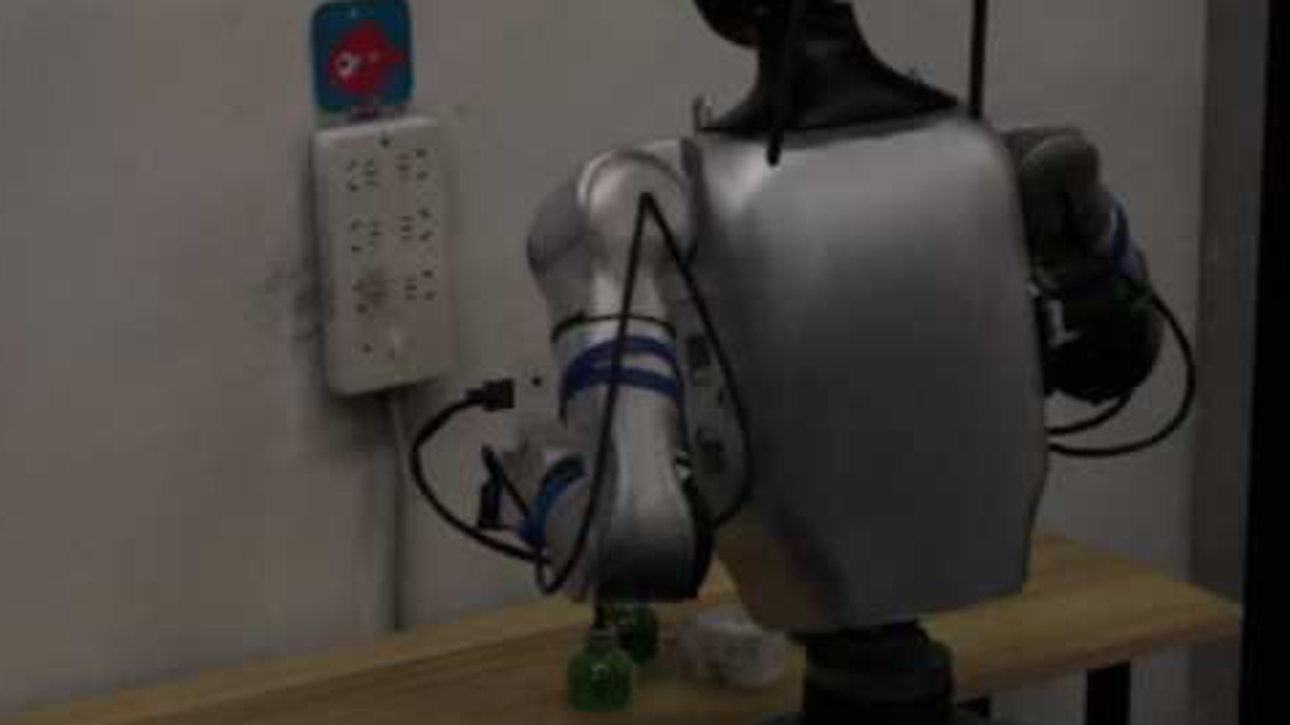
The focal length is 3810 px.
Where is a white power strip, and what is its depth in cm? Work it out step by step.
Position in the image: (361, 193)
Edges: (373, 119), (390, 386)
Apparent span = √((390 - 373)² + (386 - 119)²) = 268 px
Actual span ≈ 18.1 cm
Distance from the camera = focal length · actual span / apparent span = 3810 · 18.1 / 268 = 257.3 cm
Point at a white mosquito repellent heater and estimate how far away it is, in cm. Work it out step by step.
Position in the image: (715, 637)
Edges: (676, 646), (783, 646)
Apparent span = 783 - 676 = 107 px
Actual span ≈ 7.5 cm
Distance from the camera = focal length · actual span / apparent span = 3810 · 7.5 / 107 = 267.1 cm
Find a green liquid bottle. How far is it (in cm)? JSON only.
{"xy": [601, 685], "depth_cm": 245.8}
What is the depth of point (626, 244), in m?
2.07
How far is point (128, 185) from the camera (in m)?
2.44
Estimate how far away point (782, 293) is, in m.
2.10
